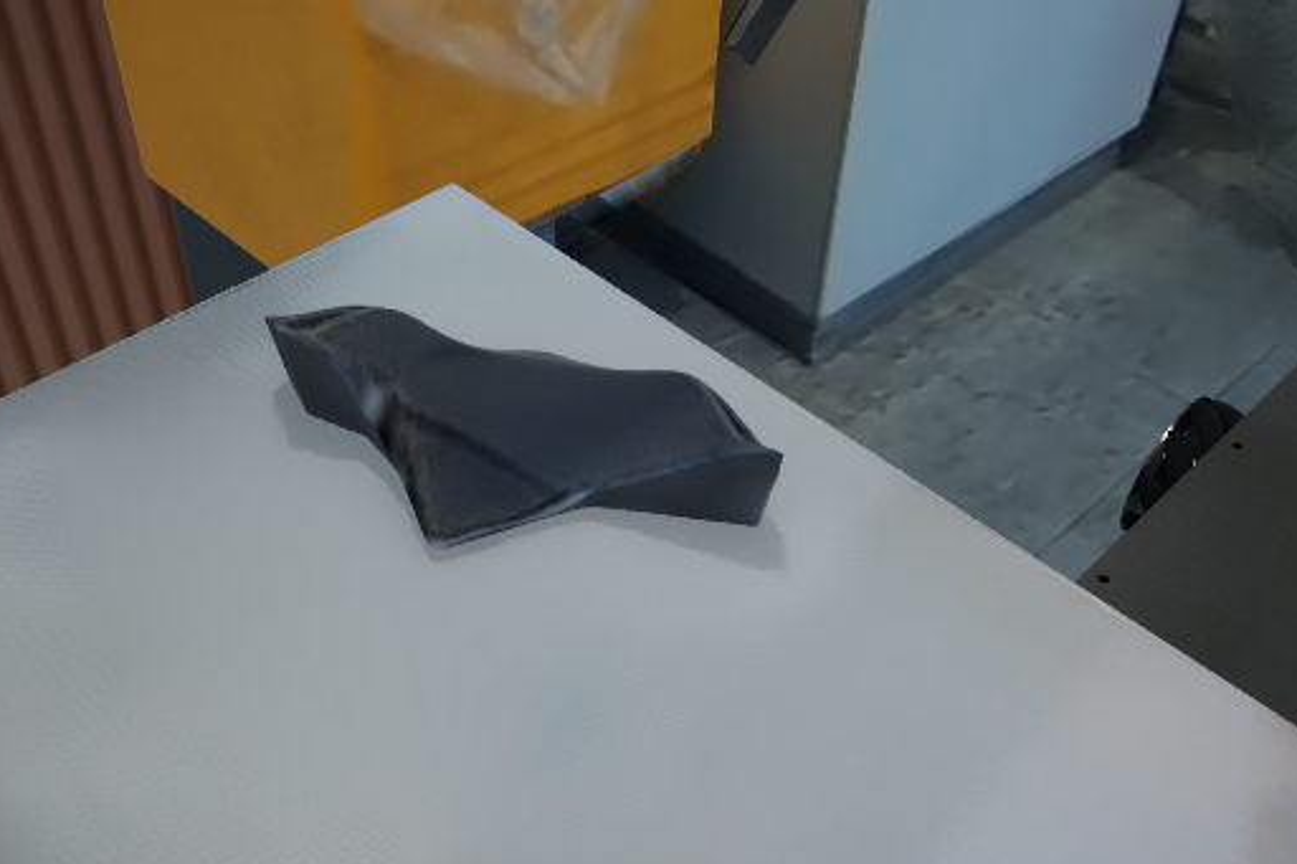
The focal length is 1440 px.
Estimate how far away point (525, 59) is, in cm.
139.3
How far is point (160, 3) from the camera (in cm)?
133.9
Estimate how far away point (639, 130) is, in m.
1.582
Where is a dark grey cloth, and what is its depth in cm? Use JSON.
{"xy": [591, 434], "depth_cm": 48.5}
